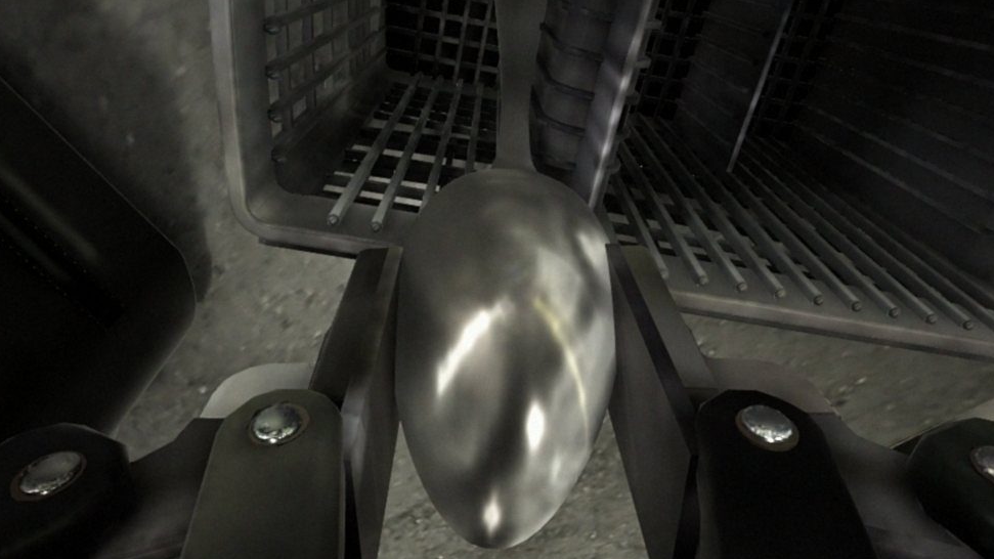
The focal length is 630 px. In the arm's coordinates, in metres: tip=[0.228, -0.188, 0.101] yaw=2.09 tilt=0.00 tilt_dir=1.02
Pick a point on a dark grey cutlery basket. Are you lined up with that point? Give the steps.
Dark grey cutlery basket: pixel (940, 26)
Going straight down, the gripper lands at: (503, 283)
Error right in the image ≈ 0.111 m
Error up in the image ≈ 0.035 m
Image right, in the arm's axes = (cos(yaw), sin(yaw)) = (cos(2.09), sin(2.09)) = (-0.496, 0.868)
Image up, in the arm's axes = (-sin(yaw), cos(yaw)) = (-0.868, -0.496)
Move = error right × image right + error up × image up = 0.111 × (-0.496, 0.868) + 0.035 × (-0.868, -0.496) = (-0.085, 0.079) m
Target = tip + move = (0.228, -0.188) + (-0.085, 0.079) = (0.143, -0.109) m
Distance to move = √((-0.085)² + 0.079²) = 0.116 m
Lined up (within 0.02 m)? 0.116 ≥ 0.02, so no
